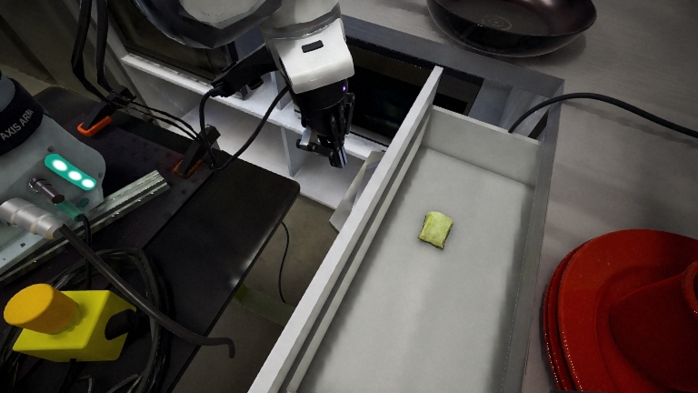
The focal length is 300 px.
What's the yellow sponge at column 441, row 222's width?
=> about 48 mm
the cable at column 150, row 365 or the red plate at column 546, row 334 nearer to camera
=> the red plate
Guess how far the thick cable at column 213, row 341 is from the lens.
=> about 365 mm
